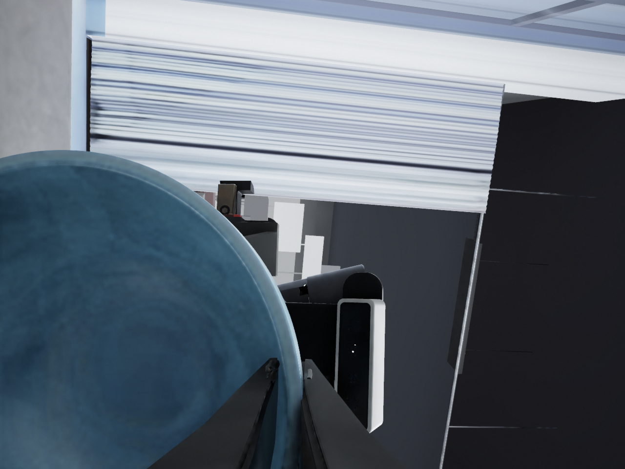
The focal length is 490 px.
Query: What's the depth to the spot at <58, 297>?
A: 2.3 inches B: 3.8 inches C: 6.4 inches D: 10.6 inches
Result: C
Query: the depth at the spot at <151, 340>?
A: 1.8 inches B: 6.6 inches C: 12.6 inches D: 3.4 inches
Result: B
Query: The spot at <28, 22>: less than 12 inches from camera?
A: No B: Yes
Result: A
